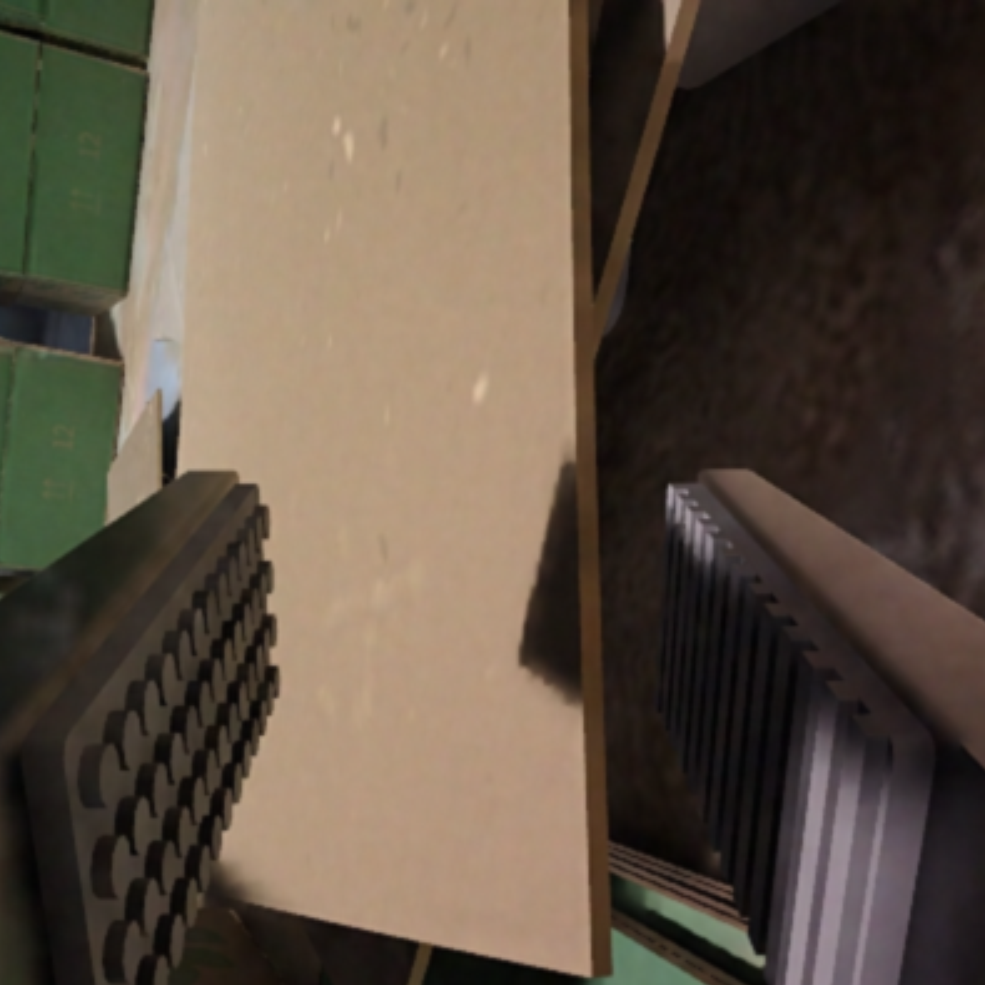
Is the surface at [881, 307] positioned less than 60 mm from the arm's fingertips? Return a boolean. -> False
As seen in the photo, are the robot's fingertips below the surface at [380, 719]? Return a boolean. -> False.
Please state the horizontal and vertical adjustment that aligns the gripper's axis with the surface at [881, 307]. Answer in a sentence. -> Go 70 mm right and 19 mm up.
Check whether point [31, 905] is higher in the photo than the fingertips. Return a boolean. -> False.
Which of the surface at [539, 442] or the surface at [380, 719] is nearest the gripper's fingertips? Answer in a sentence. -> That would be the surface at [539, 442].
